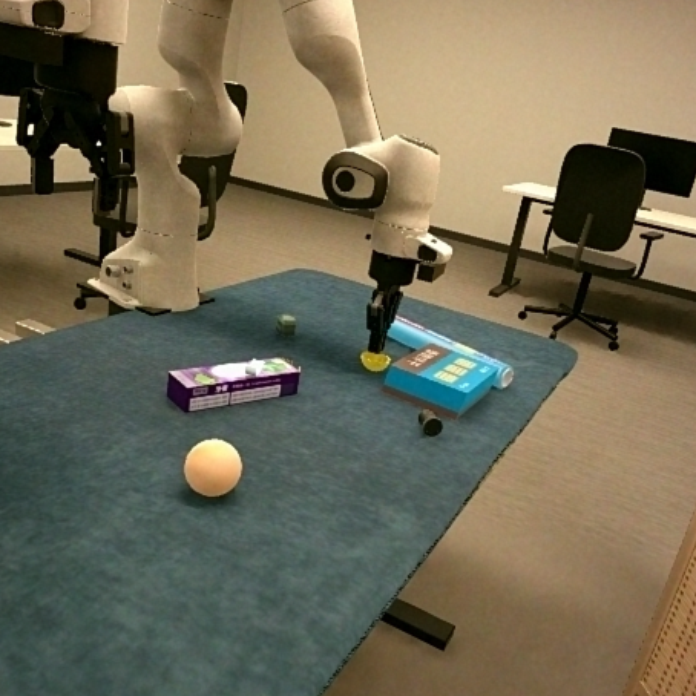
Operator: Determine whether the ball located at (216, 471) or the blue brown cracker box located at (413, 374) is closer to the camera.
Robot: The ball.
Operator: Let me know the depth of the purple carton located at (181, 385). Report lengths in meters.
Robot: 0.97m.
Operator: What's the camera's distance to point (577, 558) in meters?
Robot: 2.12m.
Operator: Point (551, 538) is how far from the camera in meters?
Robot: 2.20m.
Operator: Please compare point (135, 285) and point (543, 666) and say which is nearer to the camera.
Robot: Point (135, 285).
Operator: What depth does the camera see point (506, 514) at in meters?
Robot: 2.29m.
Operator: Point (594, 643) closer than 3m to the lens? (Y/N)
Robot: Y.
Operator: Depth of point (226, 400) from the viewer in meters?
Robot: 1.01m.
